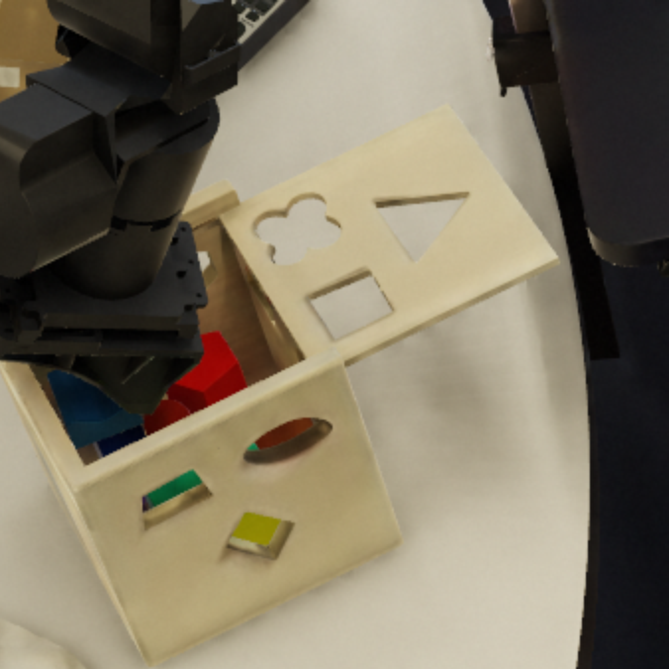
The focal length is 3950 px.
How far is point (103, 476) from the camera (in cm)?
181.5
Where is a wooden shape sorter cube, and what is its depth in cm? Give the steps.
Pixel: (297, 359)
Endpoints: (53, 491), (548, 243)
Size in the image = √((548 − 53)² + (491 − 243)²) = 554 px
True size ≈ 26.1 cm
Depth = focal length × true size / size in the image = 3950 × 26.1 / 554 = 186.1 cm
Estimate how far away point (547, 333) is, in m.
1.993
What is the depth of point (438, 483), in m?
1.948
